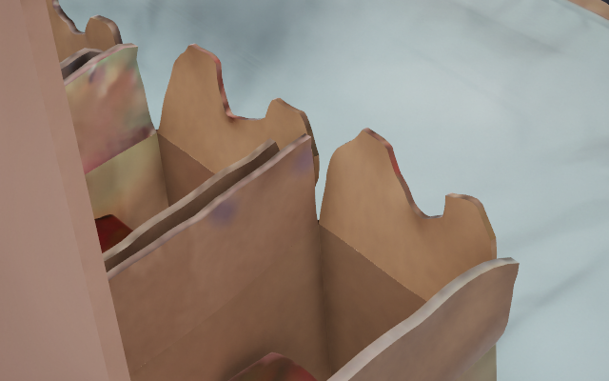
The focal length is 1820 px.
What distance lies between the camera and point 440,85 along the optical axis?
1158mm

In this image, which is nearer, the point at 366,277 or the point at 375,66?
the point at 366,277

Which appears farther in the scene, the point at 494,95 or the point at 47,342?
the point at 494,95

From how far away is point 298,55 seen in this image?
46.98 inches

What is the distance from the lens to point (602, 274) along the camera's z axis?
101.7 cm

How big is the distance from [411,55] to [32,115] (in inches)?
34.41

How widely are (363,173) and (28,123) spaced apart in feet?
1.67

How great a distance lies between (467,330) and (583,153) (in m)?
0.36

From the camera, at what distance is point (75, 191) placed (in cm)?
33.1

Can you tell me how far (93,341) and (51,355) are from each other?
0.073 feet

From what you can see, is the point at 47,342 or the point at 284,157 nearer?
the point at 47,342

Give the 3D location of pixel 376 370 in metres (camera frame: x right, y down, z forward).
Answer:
(0.028, 0.071, 0.719)

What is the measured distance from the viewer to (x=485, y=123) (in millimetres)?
1126

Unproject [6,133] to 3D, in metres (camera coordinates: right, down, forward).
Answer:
(-0.054, -0.010, 0.333)

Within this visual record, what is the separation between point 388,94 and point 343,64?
45mm

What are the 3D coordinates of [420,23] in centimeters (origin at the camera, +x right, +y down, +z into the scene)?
(7.7, -11.1, 121.1)

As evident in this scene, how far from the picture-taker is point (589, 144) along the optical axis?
1.10 m

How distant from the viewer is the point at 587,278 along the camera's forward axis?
101.5cm

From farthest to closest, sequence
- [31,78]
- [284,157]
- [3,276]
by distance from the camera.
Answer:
[284,157] > [3,276] > [31,78]

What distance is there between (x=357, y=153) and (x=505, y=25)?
400mm

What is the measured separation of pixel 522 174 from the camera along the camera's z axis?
1.09 meters

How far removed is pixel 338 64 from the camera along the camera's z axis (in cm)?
118.3

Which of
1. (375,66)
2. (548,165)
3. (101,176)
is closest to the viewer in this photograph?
(101,176)
